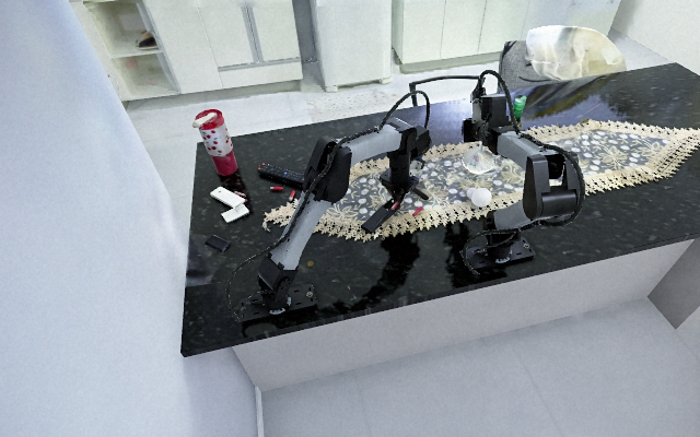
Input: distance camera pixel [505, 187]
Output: The distance from the camera to pixel [505, 187] comes out to 1.34 meters.
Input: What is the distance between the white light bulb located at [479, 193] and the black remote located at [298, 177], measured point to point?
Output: A straight line from the white light bulb located at [479, 193] to the black remote located at [298, 177] would be 0.60 meters long.
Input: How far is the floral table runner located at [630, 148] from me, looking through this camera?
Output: The distance between the lens and the floral table runner located at [630, 148] is 1.44 meters.
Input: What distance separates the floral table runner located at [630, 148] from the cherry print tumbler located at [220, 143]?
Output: Straight-line distance, the floral table runner located at [630, 148] to the cherry print tumbler located at [220, 143]: 1.42 meters.
